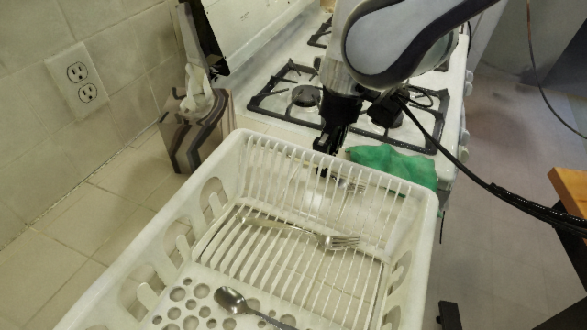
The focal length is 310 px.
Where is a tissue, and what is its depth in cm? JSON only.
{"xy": [196, 86], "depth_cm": 55.5}
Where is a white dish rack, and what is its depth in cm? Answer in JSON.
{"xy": [105, 292], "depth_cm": 34.1}
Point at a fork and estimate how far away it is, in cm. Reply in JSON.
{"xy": [323, 242], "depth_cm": 49.4}
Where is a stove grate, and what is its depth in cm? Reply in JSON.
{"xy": [286, 117], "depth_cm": 75.6}
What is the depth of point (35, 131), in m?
0.48
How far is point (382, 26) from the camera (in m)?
0.32
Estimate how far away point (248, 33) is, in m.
0.73
